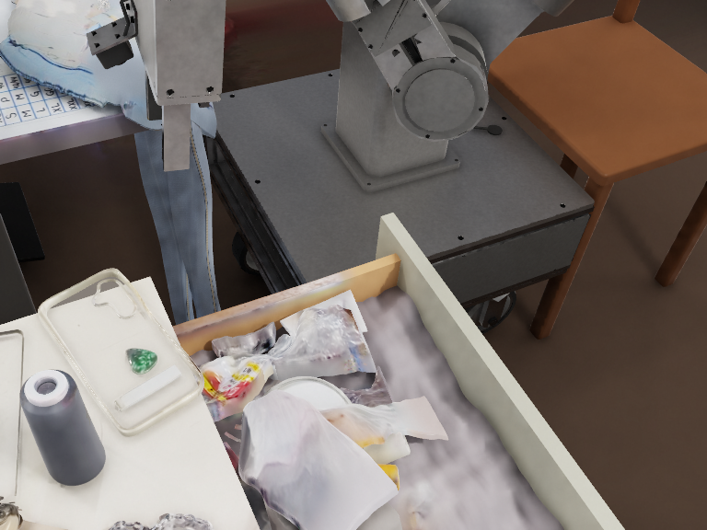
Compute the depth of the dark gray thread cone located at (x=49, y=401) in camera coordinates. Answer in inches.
20.5 in

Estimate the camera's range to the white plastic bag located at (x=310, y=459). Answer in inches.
24.4 in

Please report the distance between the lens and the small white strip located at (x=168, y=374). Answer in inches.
26.3 in

